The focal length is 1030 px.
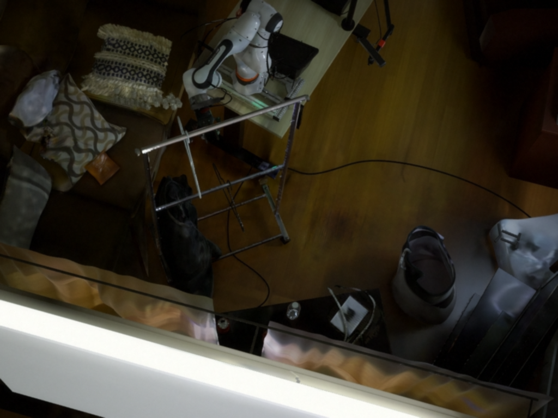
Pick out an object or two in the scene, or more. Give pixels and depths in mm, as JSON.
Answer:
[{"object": "woven pillow", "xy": [137, 47], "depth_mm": 5666}, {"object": "white cloth", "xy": [34, 108], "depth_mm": 5345}, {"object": "metal clothes rack", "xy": [295, 117], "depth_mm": 4624}, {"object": "white paper card", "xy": [352, 314], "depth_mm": 5393}, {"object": "orange snack bag", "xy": [102, 165], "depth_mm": 5536}, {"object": "wavy patterned pillow", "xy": [67, 130], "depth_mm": 5382}]

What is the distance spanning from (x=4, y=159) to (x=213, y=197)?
4.087 feet

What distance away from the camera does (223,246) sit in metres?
5.95

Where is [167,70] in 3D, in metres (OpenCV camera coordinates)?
(-0.627, -0.780, 5.793)

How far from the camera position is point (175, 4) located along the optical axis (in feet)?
19.53

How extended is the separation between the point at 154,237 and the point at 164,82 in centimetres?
87.6

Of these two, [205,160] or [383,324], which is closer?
[383,324]

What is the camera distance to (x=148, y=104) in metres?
5.58

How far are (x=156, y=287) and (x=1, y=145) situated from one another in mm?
2254

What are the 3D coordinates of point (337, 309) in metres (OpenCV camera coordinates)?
(0.307, 0.530, 5.399)

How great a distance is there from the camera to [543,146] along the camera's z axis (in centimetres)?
574.4

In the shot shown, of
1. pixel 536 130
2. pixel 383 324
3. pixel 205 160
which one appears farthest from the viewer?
pixel 205 160

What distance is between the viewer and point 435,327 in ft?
19.22

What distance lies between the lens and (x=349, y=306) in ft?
17.74

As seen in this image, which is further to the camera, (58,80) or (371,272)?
(371,272)

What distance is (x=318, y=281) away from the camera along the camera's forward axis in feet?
19.38

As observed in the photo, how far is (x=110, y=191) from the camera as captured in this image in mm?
5523

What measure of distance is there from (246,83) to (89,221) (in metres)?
1.11
